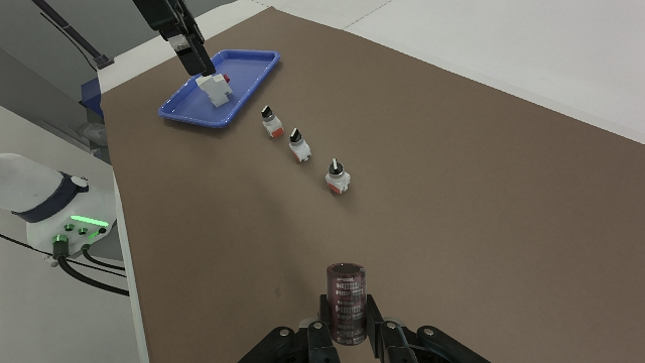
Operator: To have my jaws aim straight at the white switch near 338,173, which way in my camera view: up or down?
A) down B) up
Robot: B
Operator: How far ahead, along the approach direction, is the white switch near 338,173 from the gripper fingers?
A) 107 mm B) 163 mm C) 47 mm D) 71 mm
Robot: B
